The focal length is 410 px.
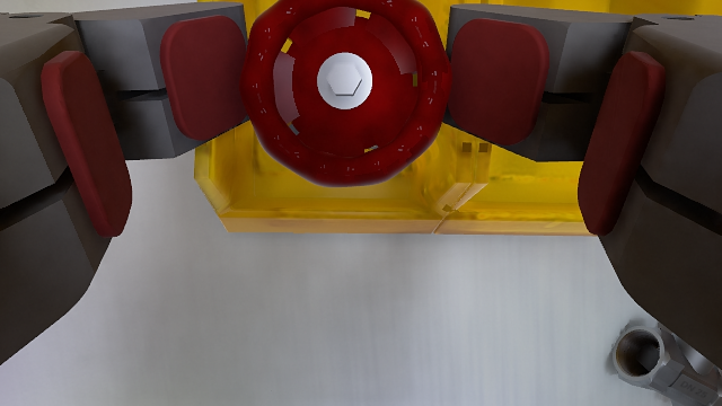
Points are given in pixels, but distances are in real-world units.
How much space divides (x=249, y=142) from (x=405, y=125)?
145 mm

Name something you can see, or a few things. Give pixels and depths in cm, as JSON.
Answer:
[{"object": "gate valve", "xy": [405, 77], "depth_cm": 12.2}]

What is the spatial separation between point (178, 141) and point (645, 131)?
0.338ft

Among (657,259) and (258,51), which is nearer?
(657,259)

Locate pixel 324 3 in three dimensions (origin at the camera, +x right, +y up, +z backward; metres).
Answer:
(-0.010, 0.056, -0.115)

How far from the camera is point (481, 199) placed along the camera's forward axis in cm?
26.3

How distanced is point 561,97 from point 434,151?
0.353ft

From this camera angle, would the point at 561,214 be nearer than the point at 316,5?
No

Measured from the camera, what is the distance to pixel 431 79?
0.11 metres

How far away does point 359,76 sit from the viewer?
0.11 m

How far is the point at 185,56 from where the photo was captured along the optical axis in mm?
101

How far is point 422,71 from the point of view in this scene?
115mm

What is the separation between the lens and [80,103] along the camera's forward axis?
0.212 ft

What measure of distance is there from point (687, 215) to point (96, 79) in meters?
0.10

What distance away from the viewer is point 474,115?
4.61 inches

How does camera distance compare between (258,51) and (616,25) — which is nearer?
(616,25)

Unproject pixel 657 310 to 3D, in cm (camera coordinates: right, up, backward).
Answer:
(4.5, -1.6, -6.2)

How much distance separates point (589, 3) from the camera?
0.25 m
